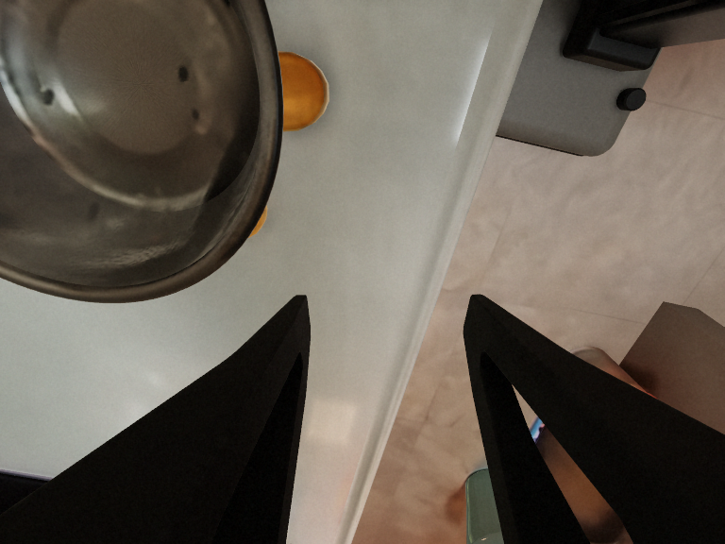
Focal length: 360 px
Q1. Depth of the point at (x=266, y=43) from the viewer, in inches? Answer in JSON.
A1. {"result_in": 4.5}

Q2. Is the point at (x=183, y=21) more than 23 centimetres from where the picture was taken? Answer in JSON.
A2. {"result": false}

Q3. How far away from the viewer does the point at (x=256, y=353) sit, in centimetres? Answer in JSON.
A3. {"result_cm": 6.2}

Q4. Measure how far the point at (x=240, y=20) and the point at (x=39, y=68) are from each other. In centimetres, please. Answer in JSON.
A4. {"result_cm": 11.0}

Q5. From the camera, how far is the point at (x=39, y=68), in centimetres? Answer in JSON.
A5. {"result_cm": 18.1}

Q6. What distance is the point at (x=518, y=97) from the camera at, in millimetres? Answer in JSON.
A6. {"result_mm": 723}

